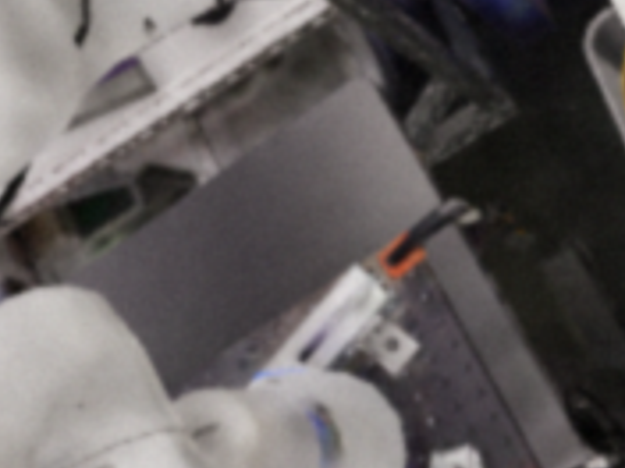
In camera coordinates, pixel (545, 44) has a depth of 8 feet.
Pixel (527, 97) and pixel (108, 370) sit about 5 feet from each other.
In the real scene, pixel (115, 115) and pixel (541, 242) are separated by 3 feet, point to point.
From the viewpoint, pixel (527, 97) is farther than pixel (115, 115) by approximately 2 feet.
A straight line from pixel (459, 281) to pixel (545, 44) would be 4 feet long.
